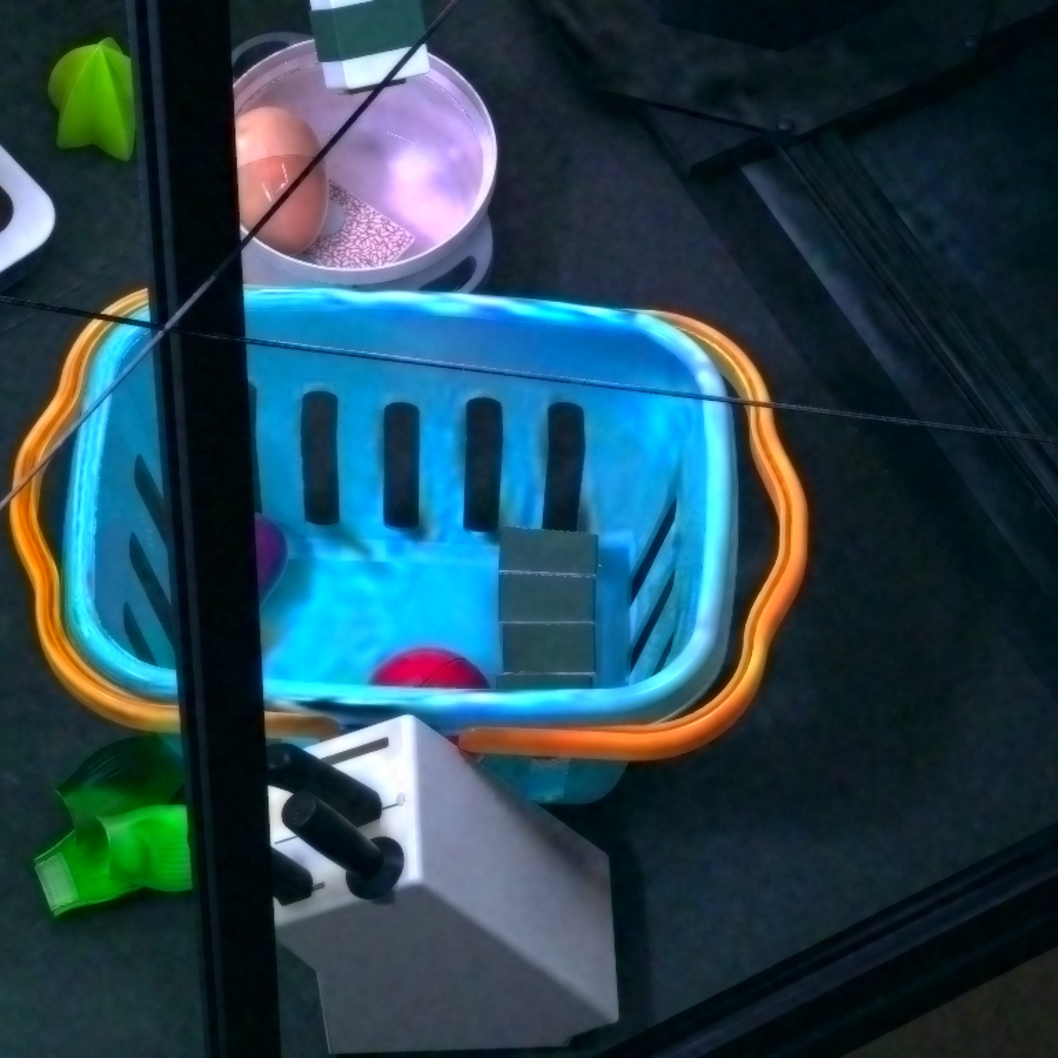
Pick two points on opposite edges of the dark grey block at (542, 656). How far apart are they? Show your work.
Actual size ≈ 3.6 cm
Edge pixels: (501, 656), (596, 656)
Apparent size = 596 − 501 = 95 px
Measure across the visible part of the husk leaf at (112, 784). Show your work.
Actual size ≈ 2.6 cm
Edge pixels: (95, 751), (128, 812)
Apparent size = √((128 − 95)² + (812 − 751)²) = 69 px
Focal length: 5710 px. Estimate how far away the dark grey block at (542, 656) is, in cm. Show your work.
Depth = focal length × actual size ÷ apparent size = 5710 × 3.6 ÷ 95 = 216.4 cm
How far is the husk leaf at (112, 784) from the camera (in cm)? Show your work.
Depth = focal length × actual size ÷ apparent size = 5710 × 2.6 ÷ 69 = 215.2 cm
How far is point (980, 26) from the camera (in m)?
2.352
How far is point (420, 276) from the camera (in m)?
2.253
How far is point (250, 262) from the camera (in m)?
2.274
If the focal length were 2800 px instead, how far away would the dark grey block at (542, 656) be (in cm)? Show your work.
Depth = focal length × actual size ÷ apparent size = 2800 × 3.6 ÷ 95 = 106.1 cm
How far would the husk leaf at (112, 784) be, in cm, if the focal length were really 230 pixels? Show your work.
Depth = focal length × actual size ÷ apparent size = 230 × 2.6 ÷ 69 = 8.7 cm
